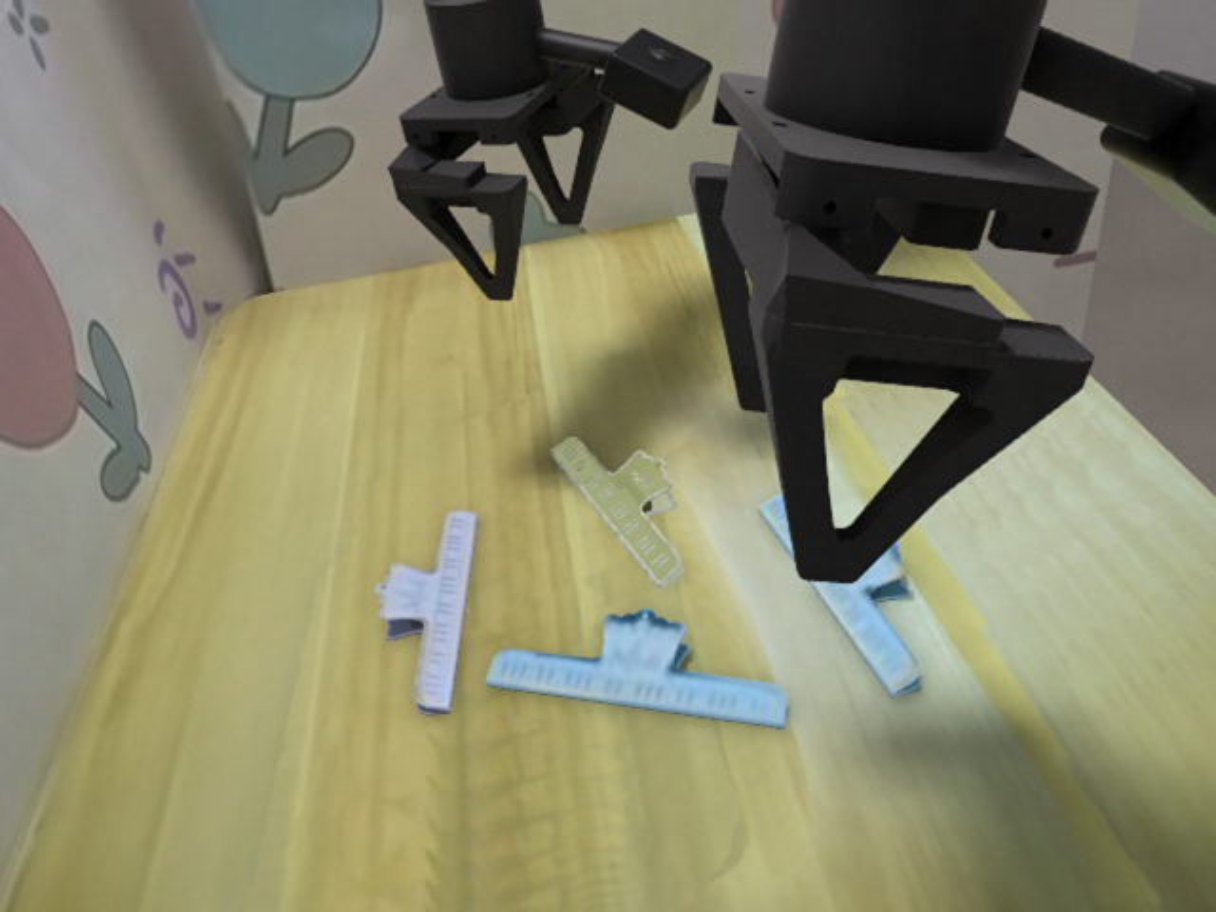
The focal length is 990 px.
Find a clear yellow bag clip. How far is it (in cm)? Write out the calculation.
Location: (626, 517)
Edge pixels: (604, 522), (666, 472)
Apparent span = √((666 − 604)² + (522 − 472)²) = 80 px
True span ≈ 4.6 cm
Depth = focal length × true span ÷ apparent span = 990 × 4.6 ÷ 80 = 56.9 cm
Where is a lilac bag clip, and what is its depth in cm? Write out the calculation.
Location: (424, 593)
Edge pixels: (380, 603), (463, 615)
Apparent span = √((463 − 380)² + (615 − 603)²) = 84 px
True span ≈ 4.3 cm
Depth = focal length × true span ÷ apparent span = 990 × 4.3 ÷ 84 = 50.7 cm
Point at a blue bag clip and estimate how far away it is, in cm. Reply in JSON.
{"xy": [895, 665], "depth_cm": 45.3}
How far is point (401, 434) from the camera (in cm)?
67.6
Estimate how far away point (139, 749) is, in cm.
48.5
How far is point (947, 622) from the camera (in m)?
0.479
